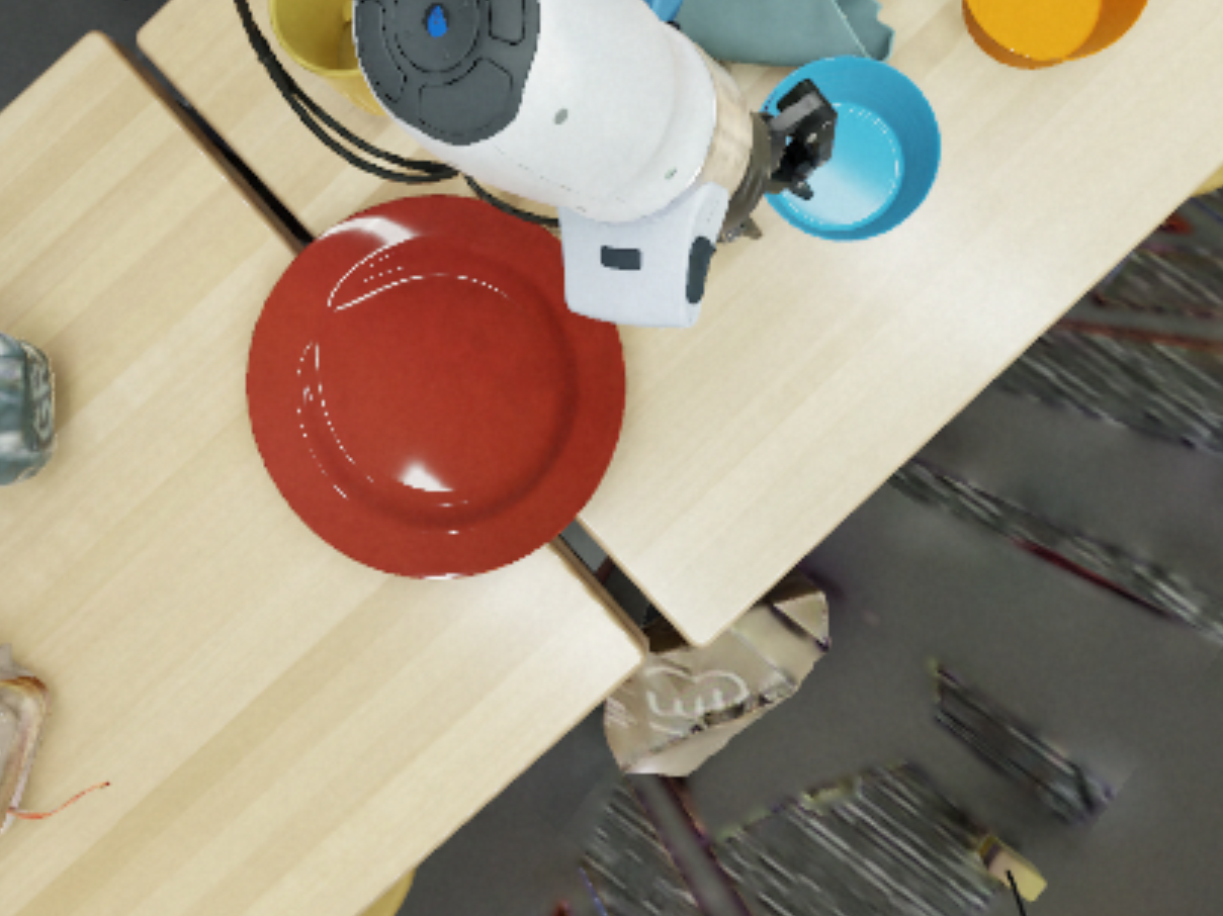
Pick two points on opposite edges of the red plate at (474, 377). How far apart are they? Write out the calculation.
Actual size ≈ 26.0 cm
Opposite edges: (328, 228), (539, 546)
Apparent size = √((539 - 328)² + (546 - 228)²) = 382 px
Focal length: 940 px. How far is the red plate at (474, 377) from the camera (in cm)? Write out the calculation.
Depth = focal length · actual size / apparent size = 940 · 26.0 / 382 = 64.0 cm
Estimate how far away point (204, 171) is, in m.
0.676
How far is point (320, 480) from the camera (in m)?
0.646
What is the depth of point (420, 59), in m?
0.299
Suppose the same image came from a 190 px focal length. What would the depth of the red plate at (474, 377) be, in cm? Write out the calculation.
Depth = focal length · actual size / apparent size = 190 · 26.0 / 382 = 12.9 cm
